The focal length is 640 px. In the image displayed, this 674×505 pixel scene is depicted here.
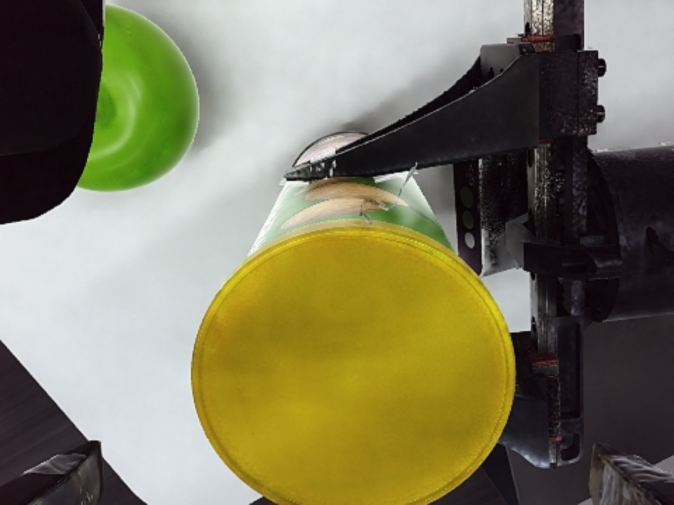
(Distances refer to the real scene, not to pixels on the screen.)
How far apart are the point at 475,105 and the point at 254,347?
0.094 meters

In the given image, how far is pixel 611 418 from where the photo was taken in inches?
22.61

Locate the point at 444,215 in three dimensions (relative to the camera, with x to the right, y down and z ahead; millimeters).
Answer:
(57, -20, 341)

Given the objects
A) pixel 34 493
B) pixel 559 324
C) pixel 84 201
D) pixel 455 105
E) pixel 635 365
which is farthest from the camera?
pixel 635 365

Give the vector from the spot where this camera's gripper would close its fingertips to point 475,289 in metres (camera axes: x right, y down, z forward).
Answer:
(0.027, -0.032, 0.018)

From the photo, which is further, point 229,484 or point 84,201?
point 229,484

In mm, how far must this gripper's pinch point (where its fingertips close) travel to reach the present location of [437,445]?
36

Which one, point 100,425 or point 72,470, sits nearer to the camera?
point 72,470

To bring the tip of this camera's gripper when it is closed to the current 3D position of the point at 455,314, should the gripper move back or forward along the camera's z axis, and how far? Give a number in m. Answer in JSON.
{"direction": "forward", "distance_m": 0.020}

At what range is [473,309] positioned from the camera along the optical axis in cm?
13.5

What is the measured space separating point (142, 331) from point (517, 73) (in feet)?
0.865

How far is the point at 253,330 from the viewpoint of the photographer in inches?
5.42

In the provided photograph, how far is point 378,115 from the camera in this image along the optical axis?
32.7cm

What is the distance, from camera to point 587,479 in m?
0.531

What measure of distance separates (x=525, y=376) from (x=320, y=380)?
104 mm

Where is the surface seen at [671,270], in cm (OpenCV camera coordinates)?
(10.0, 0.5, 19.1)

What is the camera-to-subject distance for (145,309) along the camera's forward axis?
36.0 centimetres

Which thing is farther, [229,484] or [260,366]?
[229,484]

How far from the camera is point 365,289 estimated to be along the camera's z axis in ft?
0.441

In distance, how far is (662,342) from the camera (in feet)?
2.038

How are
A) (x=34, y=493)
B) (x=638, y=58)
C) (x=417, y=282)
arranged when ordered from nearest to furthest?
1. (x=34, y=493)
2. (x=417, y=282)
3. (x=638, y=58)

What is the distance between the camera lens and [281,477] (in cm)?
14.8

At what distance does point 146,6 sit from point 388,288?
0.244 m

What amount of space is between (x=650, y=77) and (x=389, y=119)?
0.433 ft

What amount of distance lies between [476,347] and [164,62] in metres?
0.191

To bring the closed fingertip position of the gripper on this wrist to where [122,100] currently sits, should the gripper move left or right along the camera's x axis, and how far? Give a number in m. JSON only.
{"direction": "left", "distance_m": 0.087}

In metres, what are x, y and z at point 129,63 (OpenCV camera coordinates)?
(-0.082, -0.075, 0.256)
